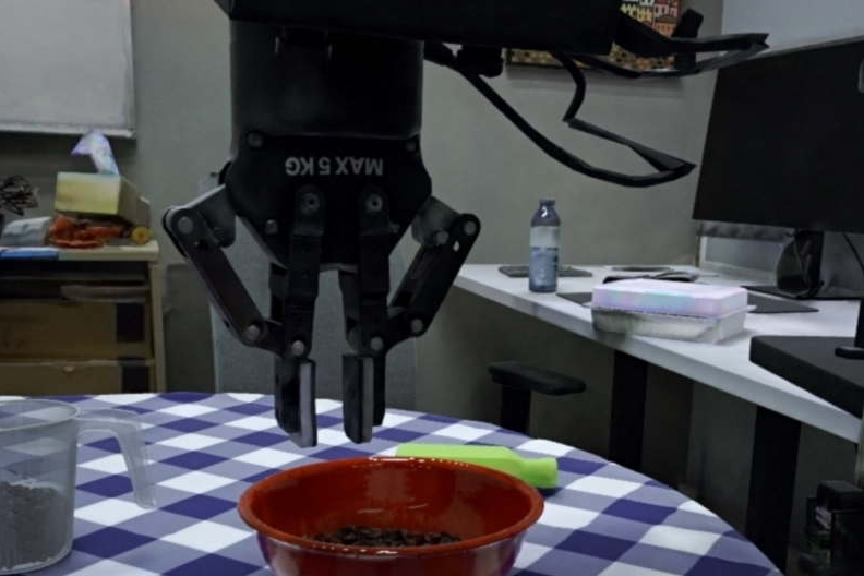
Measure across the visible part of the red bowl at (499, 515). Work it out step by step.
Real span: about 13.4 cm
Opposite edges: (257, 542), (523, 542)
Span in pixels = 523 - 257 = 266 px
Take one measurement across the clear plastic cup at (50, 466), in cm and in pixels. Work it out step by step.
Real span: about 10.2 cm
Opposite edges: (50, 400), (50, 564)
Span in pixels = 564 - 400 = 164 px
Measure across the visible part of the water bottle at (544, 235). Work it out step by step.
Real span: about 18.2 cm
Opposite edges: (543, 293), (546, 198)
Span in pixels = sqrt((546 - 543)^2 + (293 - 198)^2) = 95 px
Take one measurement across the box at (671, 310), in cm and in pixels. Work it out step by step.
Real span: about 24.8 cm
Opposite edges: (583, 303), (745, 317)
Span in pixels = sqrt((745 - 583)^2 + (317 - 303)^2) = 163 px
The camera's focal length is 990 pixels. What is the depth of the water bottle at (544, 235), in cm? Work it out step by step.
Depth = focal length * real span / span in pixels = 990 * 18.2 / 95 = 189.7 cm
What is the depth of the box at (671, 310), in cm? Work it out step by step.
Depth = focal length * real span / span in pixels = 990 * 24.8 / 163 = 150.6 cm
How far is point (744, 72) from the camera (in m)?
2.176
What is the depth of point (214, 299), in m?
0.384
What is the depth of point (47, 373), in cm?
191.0
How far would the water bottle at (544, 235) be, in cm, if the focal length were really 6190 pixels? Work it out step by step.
Depth = focal length * real span / span in pixels = 6190 * 18.2 / 95 = 1185.9 cm
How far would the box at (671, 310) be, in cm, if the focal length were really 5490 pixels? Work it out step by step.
Depth = focal length * real span / span in pixels = 5490 * 24.8 / 163 = 835.3 cm
